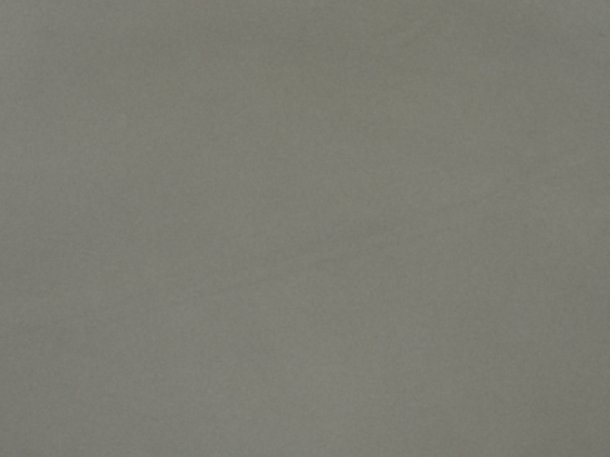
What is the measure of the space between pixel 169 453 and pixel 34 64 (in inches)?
8.91

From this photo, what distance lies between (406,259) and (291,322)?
4.4 cm

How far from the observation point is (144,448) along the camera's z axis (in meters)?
0.164

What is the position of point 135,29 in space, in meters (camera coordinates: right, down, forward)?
(-0.090, -0.106, 0.316)

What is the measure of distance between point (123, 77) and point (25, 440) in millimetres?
179

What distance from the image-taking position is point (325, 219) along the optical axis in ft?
0.718

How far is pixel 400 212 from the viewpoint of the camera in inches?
8.67

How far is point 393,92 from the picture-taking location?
0.880 feet

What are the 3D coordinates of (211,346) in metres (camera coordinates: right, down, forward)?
(-0.028, 0.035, 0.186)

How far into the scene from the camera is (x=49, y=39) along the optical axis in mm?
317

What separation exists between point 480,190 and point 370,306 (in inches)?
2.63

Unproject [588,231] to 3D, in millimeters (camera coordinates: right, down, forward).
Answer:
(102, 0, 212)

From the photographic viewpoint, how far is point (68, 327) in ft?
0.631

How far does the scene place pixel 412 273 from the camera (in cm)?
20.2

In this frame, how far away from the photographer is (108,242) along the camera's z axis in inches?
8.51

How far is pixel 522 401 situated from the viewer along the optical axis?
0.556ft

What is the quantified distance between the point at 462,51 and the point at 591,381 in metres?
0.177
